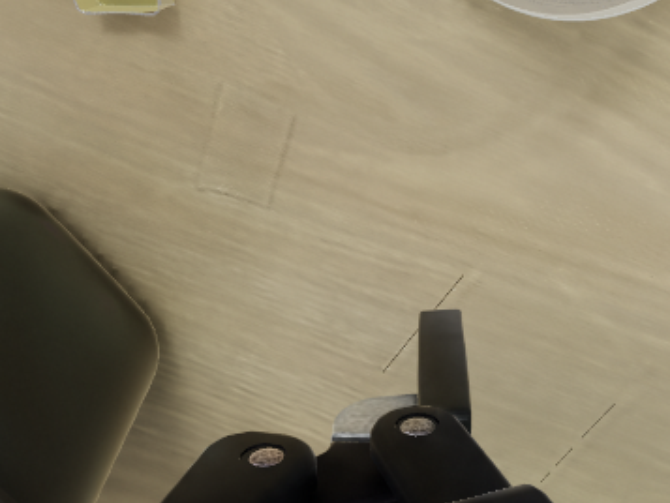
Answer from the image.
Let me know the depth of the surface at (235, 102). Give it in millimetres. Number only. 371
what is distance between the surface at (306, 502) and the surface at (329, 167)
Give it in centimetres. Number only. 27.0
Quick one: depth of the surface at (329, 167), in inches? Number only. 14.8
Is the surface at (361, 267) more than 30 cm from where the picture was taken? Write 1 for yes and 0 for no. 1
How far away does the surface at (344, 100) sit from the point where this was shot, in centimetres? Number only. 36.6
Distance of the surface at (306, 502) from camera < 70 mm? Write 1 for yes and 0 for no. 0
